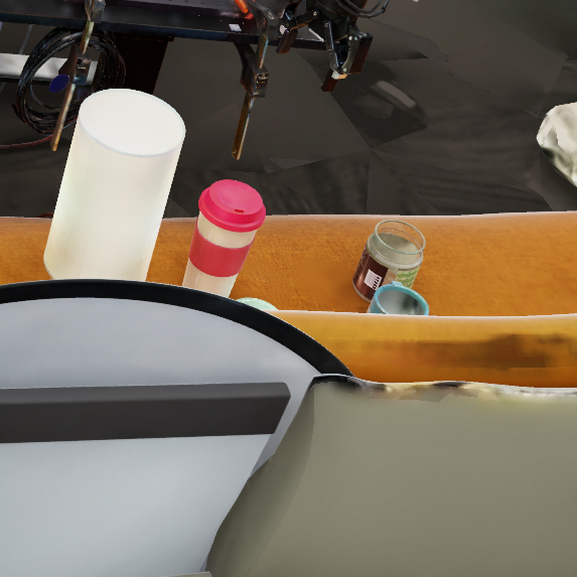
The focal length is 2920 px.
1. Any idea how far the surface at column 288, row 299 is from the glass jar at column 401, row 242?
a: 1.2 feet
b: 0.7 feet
b: 0.7 feet
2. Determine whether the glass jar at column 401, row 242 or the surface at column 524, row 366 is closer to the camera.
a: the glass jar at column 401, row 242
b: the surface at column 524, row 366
b: the surface at column 524, row 366
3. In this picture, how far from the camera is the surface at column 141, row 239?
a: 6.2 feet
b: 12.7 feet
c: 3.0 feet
b: 12.7 feet
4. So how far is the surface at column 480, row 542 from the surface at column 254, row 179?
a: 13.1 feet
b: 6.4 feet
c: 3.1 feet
b: 6.4 feet
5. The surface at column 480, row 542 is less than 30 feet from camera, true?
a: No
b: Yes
b: Yes
